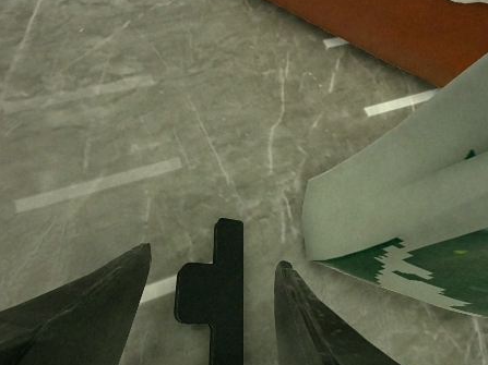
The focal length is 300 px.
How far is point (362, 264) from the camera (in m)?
0.165
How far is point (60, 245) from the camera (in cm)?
20.2
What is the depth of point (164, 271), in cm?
20.2
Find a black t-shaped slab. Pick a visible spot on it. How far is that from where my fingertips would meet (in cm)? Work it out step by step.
Where the fingertips would meet: pixel (212, 248), depth ≈ 13.4 cm
Black t-shaped slab: pixel (216, 303), depth ≈ 18.7 cm
Ahead = object depth - fingertip depth = 18.7 - 13.4 = 5.3 cm
Right of the fingertips ≈ -0.3 cm
Down from the fingertips ≈ 4.4 cm
Total distance = sqrt(ahead^2 + right^2 + down^2) = sqrt(5.3^2 + (-0.3)^2 + 4.4^2) = 6.9 cm
